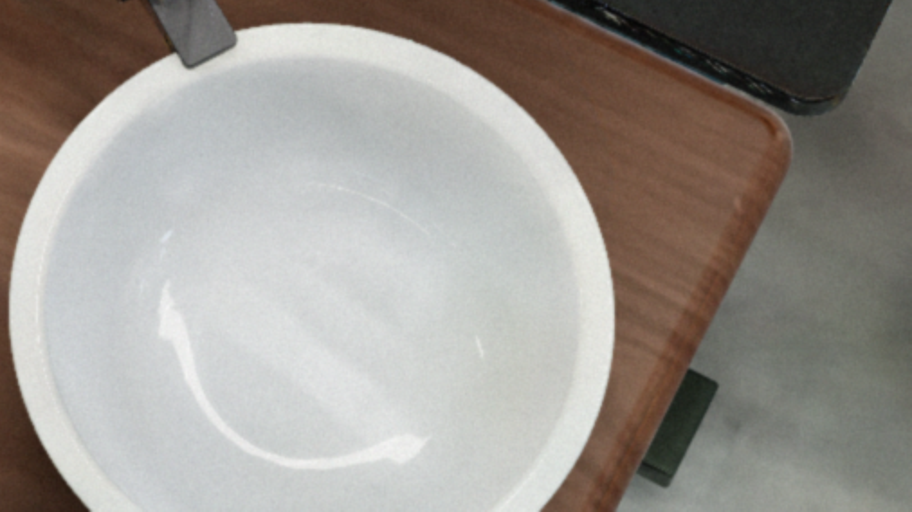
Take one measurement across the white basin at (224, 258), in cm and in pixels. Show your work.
Real span ≈ 20.7 cm
Edge pixels: (13, 267), (608, 267)
Apparent span = 608 − 13 = 595 px
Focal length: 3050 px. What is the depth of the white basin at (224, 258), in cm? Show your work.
Depth = focal length × real span / apparent span = 3050 × 20.7 / 595 = 106.1 cm
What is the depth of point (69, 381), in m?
1.060
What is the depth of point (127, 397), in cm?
109.9
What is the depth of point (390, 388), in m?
1.115
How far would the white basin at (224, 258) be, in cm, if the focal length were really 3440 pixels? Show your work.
Depth = focal length × real span / apparent span = 3440 × 20.7 / 595 = 119.7 cm
